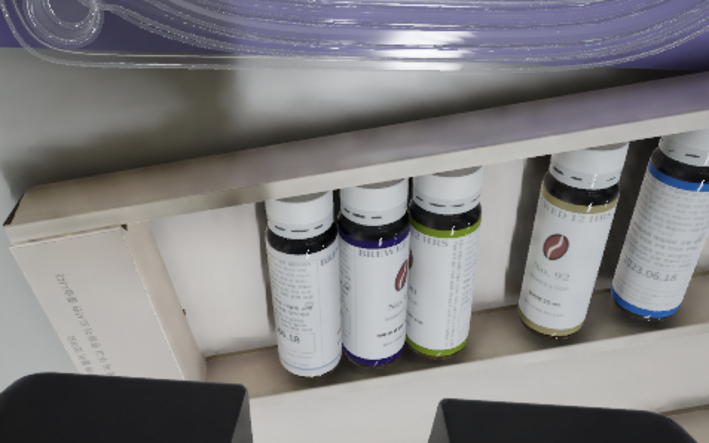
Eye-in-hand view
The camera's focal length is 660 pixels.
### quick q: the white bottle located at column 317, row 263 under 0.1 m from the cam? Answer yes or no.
No

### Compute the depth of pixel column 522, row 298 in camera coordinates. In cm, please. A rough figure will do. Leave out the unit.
24

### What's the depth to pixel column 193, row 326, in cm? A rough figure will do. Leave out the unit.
25

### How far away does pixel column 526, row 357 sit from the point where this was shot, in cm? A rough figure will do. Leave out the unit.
25

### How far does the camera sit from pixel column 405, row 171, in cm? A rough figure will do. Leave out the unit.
19

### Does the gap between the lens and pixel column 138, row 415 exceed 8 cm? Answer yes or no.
No

